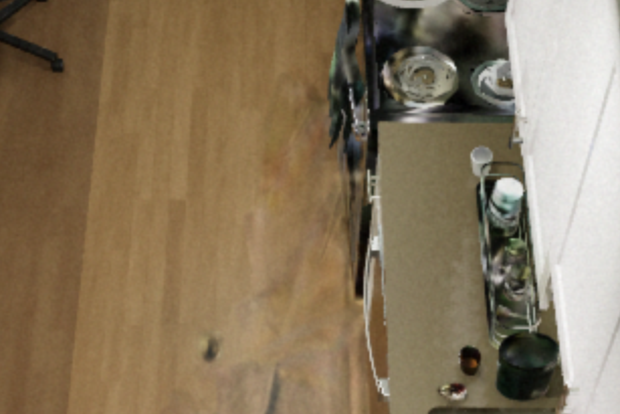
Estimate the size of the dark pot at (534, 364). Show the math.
Actual span ≈ 18.6 cm
Edges: (521, 401), (531, 331)
Span in the image = √((531 − 521)² + (401 − 331)²) = 71 px
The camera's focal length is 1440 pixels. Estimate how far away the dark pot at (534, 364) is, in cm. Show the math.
Distance from the camera = focal length × actual span ÷ span in the image = 1440 × 18.6 ÷ 71 = 377.2 cm
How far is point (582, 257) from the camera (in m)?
2.981
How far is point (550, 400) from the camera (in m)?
3.782
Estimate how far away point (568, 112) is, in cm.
314.7
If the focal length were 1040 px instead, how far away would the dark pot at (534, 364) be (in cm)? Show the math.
Distance from the camera = focal length × actual span ÷ span in the image = 1040 × 18.6 ÷ 71 = 272.5 cm
